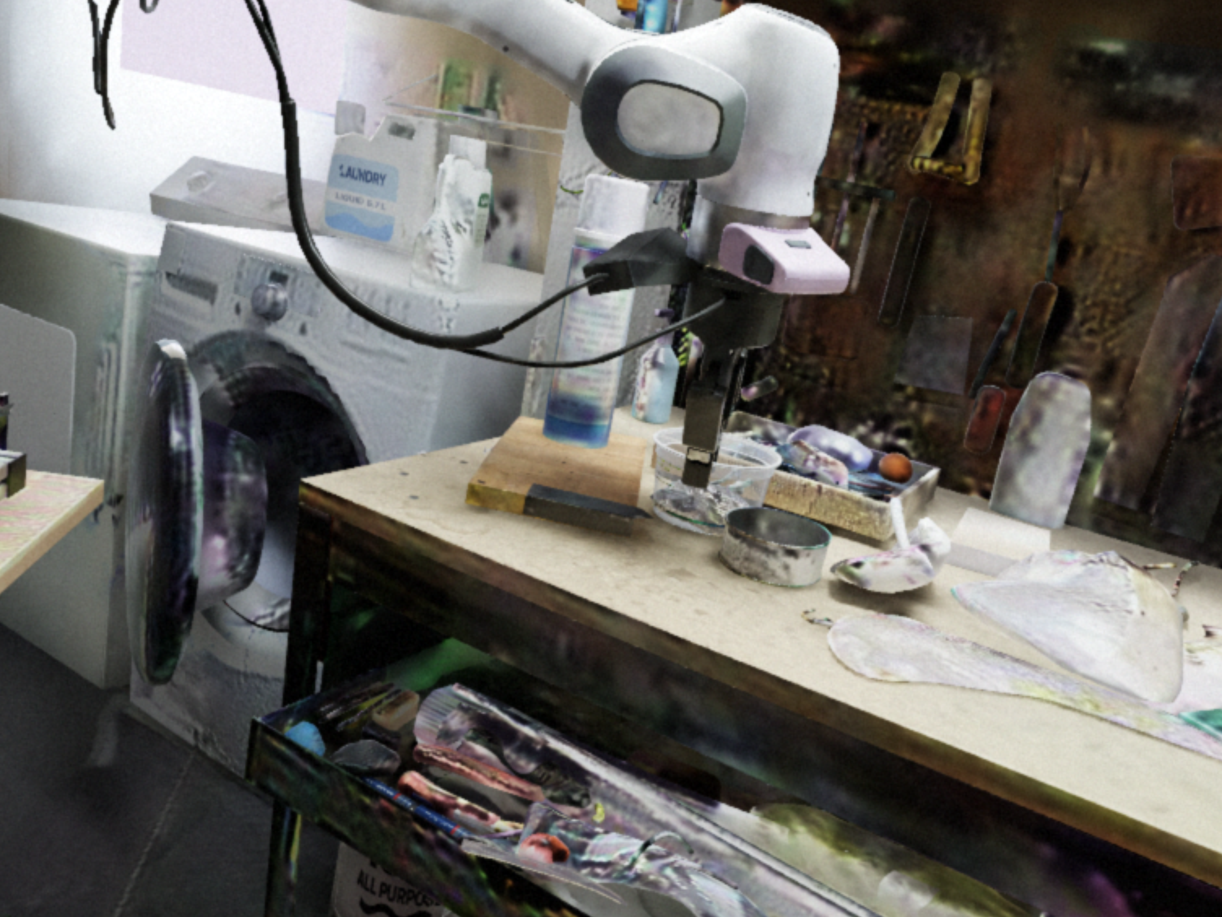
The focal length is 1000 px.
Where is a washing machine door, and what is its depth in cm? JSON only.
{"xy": [199, 530], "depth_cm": 136.2}
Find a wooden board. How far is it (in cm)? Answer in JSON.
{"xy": [502, 482], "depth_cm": 82.4}
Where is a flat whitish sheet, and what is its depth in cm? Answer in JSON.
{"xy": [850, 639], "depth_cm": 68.3}
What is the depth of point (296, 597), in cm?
82.2
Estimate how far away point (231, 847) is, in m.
1.67
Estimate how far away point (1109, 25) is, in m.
1.02
